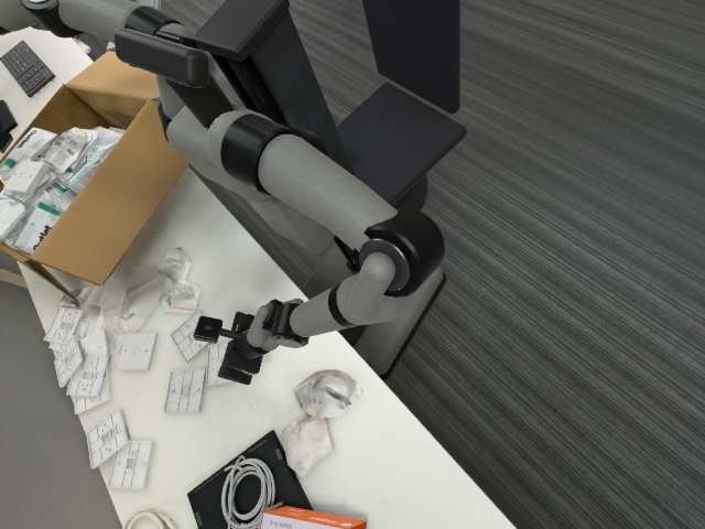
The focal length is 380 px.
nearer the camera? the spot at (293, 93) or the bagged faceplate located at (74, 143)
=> spot at (293, 93)
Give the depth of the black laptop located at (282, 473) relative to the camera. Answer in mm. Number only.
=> 697
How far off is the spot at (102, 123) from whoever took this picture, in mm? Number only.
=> 1230
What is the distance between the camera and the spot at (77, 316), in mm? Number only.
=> 979
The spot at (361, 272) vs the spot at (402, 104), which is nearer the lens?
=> spot at (361, 272)
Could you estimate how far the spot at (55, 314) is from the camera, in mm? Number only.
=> 995
